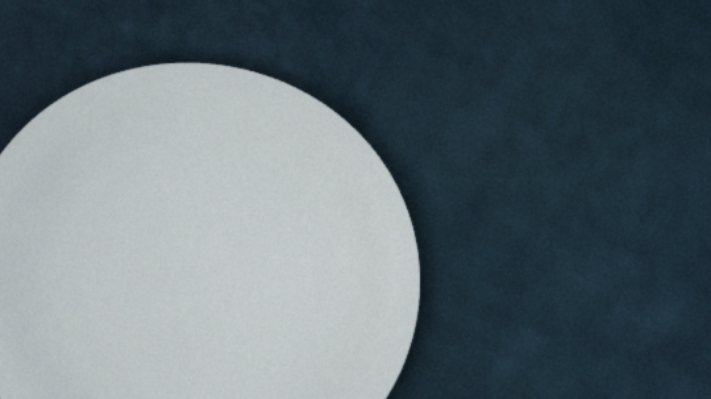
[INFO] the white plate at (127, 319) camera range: 0.947 m
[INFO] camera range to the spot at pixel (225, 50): 0.995 m
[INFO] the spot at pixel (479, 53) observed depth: 1.011 m
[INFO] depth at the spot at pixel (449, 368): 0.964 m
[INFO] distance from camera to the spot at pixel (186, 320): 0.951 m
